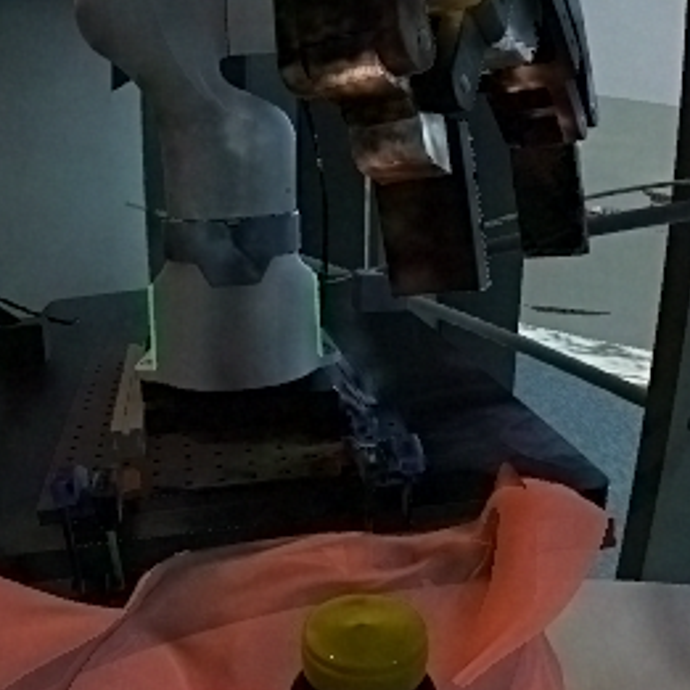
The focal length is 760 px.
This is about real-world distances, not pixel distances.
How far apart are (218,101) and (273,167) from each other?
7.1 centimetres

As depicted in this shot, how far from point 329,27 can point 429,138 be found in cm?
3.0

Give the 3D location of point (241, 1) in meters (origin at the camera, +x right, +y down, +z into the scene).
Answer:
(-0.082, -0.273, 0.562)

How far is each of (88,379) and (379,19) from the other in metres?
0.762

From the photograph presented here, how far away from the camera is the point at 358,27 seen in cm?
13.2

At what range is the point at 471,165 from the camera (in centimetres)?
15.9

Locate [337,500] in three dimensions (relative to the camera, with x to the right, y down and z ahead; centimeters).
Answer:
(-0.6, 11.5, 55.7)

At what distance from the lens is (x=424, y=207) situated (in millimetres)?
161

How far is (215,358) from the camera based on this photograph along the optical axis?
62.6 cm

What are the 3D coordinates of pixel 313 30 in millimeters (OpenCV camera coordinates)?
(-7, -60, 137)

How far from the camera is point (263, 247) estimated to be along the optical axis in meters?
0.619

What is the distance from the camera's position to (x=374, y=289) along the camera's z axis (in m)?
1.141

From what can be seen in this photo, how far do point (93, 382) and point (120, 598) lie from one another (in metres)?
0.381

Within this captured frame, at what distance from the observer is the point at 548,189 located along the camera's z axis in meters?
0.237

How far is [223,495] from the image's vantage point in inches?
21.80

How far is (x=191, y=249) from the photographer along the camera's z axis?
24.12 inches

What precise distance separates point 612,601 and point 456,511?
0.159m
